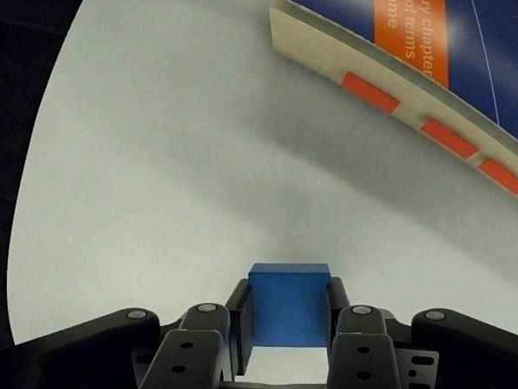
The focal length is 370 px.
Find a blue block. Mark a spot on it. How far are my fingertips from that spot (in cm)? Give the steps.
Where the fingertips would meet: at (290, 301), depth ≈ 13.8 cm
Blue block: at (294, 318), depth ≈ 12.6 cm
Ahead = object depth - fingertip depth = 12.6 - 13.8 = -1.2 cm
Right of the fingertips ≈ 0.2 cm
Down from the fingertips ≈ 0.3 cm
Straight-line distance = √(ahead² + right² + down²) = √((-1.2)² + 0.2² + 0.3²) = 1.3 cm
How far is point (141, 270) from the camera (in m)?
0.17
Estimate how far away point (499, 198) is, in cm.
17.0
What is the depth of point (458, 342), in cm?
7.4
